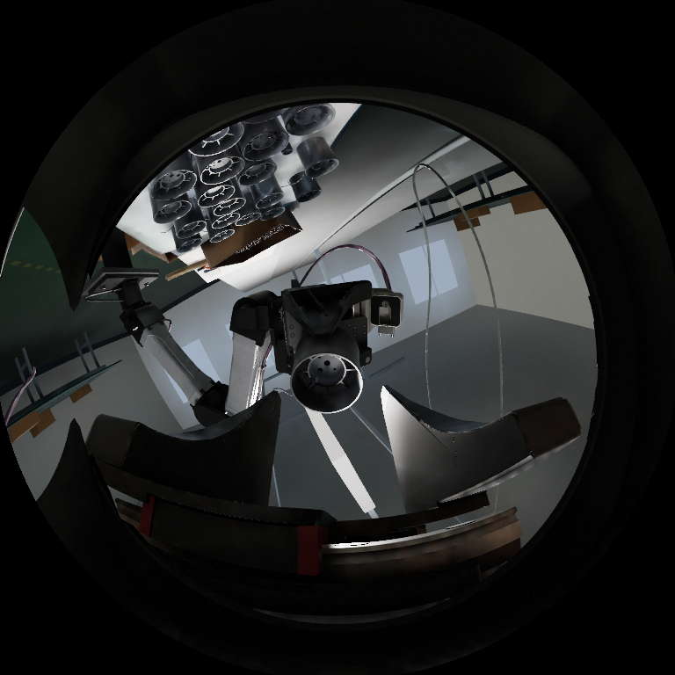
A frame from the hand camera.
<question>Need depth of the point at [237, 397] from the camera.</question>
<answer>403 mm</answer>
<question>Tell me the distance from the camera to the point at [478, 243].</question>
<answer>265 mm</answer>
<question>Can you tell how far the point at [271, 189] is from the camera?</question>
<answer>340 mm</answer>
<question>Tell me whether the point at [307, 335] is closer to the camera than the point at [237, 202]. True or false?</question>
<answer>true</answer>
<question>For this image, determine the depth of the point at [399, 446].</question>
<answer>109 mm</answer>
